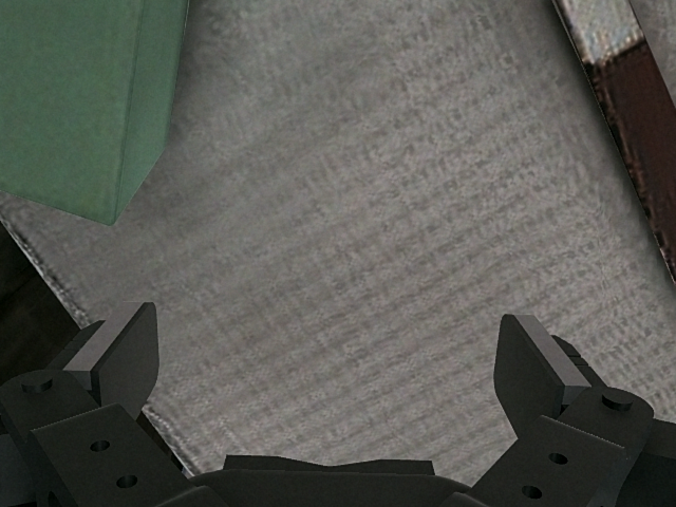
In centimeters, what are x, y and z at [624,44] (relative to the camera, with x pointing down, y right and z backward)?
(-7.6, 10.4, -21.7)

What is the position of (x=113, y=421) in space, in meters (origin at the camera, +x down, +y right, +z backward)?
(0.024, -0.032, -0.085)

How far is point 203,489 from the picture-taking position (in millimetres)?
69

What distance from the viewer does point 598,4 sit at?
21.1cm

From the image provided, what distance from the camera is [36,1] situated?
0.153 m

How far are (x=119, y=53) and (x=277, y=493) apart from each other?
0.407ft

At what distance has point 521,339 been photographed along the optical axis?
0.133 meters

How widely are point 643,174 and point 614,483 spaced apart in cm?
18.5

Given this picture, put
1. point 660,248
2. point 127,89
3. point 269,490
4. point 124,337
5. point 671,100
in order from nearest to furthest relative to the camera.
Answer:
point 269,490 < point 124,337 < point 127,89 < point 671,100 < point 660,248

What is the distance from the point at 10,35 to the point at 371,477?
5.69 inches

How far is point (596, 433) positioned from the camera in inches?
3.76

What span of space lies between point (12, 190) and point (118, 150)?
33 millimetres

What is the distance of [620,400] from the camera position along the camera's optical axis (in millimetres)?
103

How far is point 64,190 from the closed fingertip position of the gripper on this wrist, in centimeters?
8.4

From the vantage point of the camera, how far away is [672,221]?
0.246 metres

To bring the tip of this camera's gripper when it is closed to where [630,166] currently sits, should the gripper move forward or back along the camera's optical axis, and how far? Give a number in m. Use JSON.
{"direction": "forward", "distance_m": 0.080}

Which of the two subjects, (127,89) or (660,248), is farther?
(660,248)

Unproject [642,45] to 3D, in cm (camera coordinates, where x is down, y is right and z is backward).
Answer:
(-7.6, 11.1, -21.8)

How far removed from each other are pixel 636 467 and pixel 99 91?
151mm

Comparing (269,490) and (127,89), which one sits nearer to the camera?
(269,490)

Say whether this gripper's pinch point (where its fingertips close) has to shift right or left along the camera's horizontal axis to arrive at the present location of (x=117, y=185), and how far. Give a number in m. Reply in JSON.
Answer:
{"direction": "left", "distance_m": 0.059}

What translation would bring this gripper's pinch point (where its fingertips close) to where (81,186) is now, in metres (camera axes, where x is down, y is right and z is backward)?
(-0.039, -0.069, -0.012)

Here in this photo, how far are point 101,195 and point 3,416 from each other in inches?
3.27

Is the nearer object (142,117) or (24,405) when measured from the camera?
(24,405)

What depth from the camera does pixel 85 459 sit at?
7.6 centimetres

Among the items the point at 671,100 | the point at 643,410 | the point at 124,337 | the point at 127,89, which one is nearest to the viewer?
the point at 643,410

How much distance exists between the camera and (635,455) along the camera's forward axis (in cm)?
9.5
